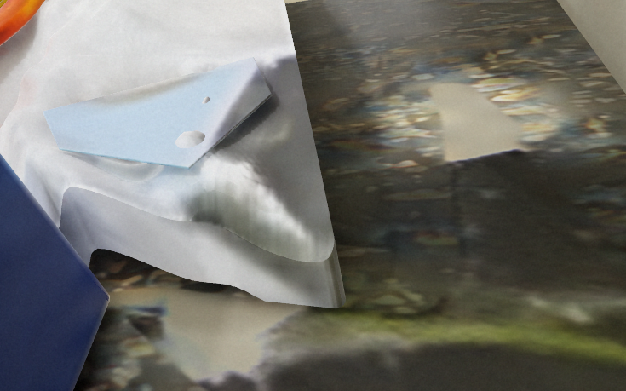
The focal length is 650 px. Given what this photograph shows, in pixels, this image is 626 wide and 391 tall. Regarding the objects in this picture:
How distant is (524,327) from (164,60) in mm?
164

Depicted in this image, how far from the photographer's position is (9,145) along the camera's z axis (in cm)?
24.8

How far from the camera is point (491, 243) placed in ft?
0.701

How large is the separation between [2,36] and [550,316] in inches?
10.55

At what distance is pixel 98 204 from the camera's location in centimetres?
20.5

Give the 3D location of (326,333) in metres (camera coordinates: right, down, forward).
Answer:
(0.004, 0.041, 0.193)

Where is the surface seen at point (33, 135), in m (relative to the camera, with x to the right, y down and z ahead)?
(-0.103, -0.022, 0.240)

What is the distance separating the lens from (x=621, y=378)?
0.538 ft

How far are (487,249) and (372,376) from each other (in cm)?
6.2

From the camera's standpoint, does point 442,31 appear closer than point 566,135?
No

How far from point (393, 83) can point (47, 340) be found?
206mm

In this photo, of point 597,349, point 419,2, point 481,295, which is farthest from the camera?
point 419,2

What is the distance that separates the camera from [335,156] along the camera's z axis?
10.84 inches

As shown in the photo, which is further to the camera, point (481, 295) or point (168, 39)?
point (168, 39)

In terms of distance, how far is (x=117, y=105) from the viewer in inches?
9.38

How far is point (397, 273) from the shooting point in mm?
209

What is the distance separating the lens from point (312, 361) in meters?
0.185

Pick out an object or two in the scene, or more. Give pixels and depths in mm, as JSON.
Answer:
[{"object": "light blue card", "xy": [120, 133], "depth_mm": 221}]
